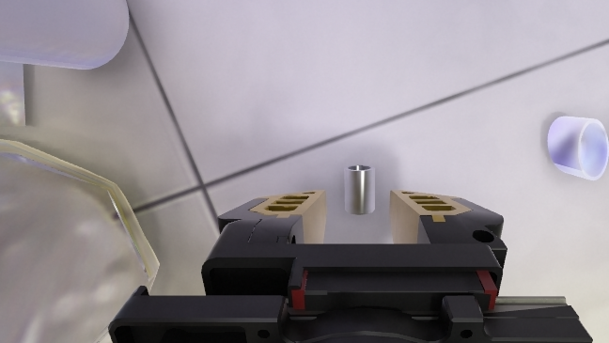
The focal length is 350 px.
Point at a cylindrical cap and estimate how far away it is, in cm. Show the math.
Pixel: (353, 175)
Edges: (359, 165), (359, 214)
Span in pixels = 214 - 165 = 49 px
Physical span ≈ 2.7 cm
Depth = focal length · physical span / span in pixels = 350 · 2.7 / 49 = 19.3 cm
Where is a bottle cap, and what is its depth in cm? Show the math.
Pixel: (569, 144)
Edges: (575, 175), (580, 117)
Span in pixels = √((580 - 575)² + (175 - 117)²) = 58 px
Physical span ≈ 3.0 cm
Depth = focal length · physical span / span in pixels = 350 · 3.0 / 58 = 18.1 cm
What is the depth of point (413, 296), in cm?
7.5
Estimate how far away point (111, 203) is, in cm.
16.7
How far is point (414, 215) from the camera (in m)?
0.115
